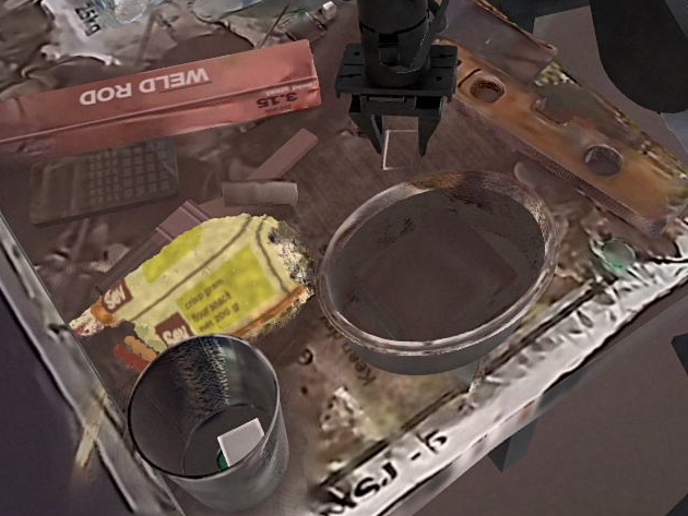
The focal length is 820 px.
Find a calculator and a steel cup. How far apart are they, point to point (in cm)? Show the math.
Calculator: pixel (61, 199), depth ≈ 81.2 cm
Steel cup: pixel (190, 407), depth ≈ 65.5 cm
Gap in the image plane ≈ 22.8 cm
Depth gap = 81.2 - 65.5 = 15.7 cm
Total distance = √(gap in the image plane² + depth gap²) = √(22.8² + 15.7²) = 27.7 cm
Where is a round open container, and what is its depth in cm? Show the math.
Position in the image: (470, 290)
Opposite edges: (347, 342), (534, 190)
Size in pixels = √((534 - 347)² + (342 - 190)²) = 241 px
True size ≈ 20.6 cm
Distance from the camera = focal length × true size / size in pixels = 820 × 20.6 / 241 = 70.1 cm
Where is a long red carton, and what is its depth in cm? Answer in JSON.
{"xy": [46, 138], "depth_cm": 82.4}
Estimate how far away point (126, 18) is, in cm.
95.8
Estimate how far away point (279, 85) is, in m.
0.84
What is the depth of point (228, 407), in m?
0.69
